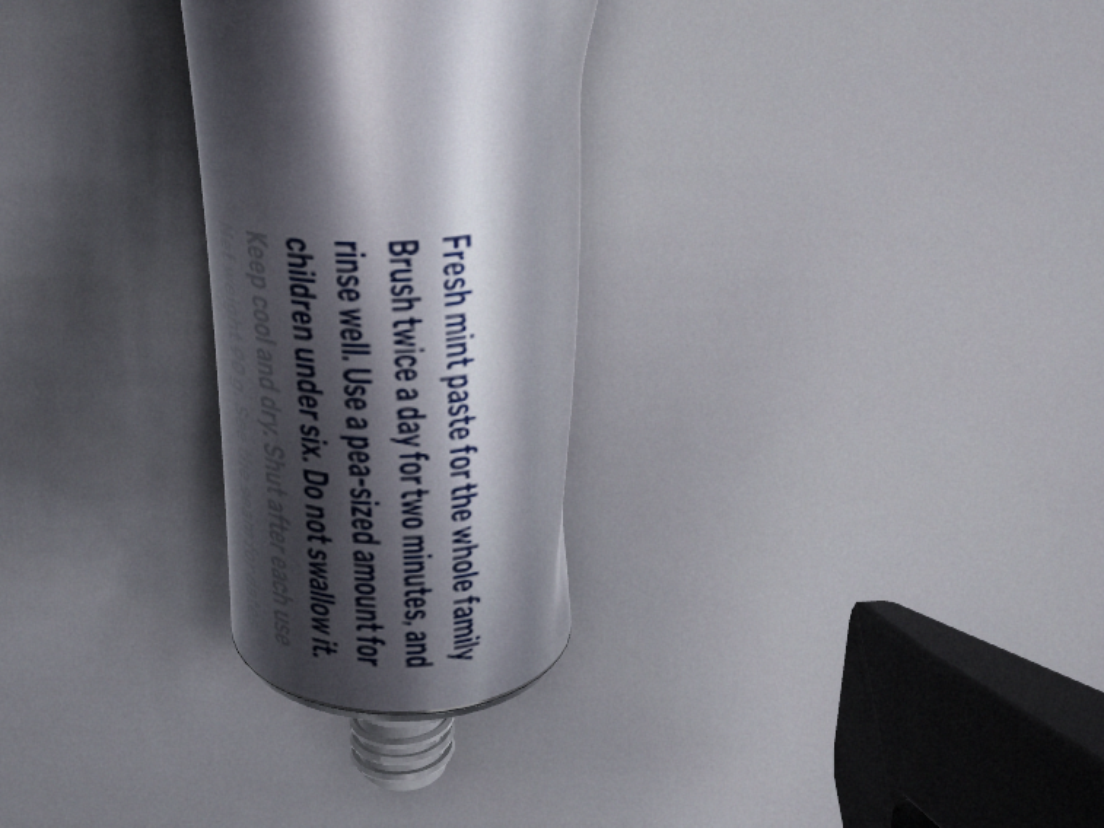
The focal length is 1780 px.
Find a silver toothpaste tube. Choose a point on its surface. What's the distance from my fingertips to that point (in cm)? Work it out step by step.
Where the fingertips would meet: pixel (374, 680), depth: about 12.4 cm
Silver toothpaste tube: pixel (344, 146), depth: about 14.3 cm
Forward = object depth - fingertip depth = 14.3 - 12.4 = 1.9 cm
Right of the fingertips: about -0.3 cm
Down from the fingertips: about -4.0 cm
Total distance = sqrt(forward^2 + right^2 + down^2) = sqrt(1.9^2 + (-0.3)^2 + (-4.0)^2) = 4.4 cm
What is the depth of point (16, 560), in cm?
20.0
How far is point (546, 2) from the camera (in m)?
0.15
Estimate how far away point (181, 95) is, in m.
0.17
